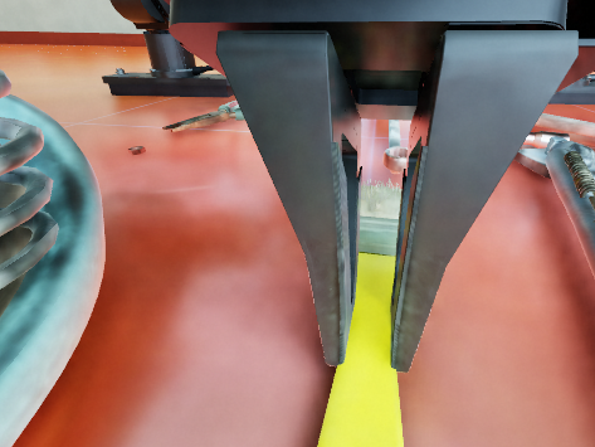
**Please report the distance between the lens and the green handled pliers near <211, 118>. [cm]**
~31.9 centimetres.

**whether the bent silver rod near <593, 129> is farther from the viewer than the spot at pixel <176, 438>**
Yes.

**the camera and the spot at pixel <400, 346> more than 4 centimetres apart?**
Yes.

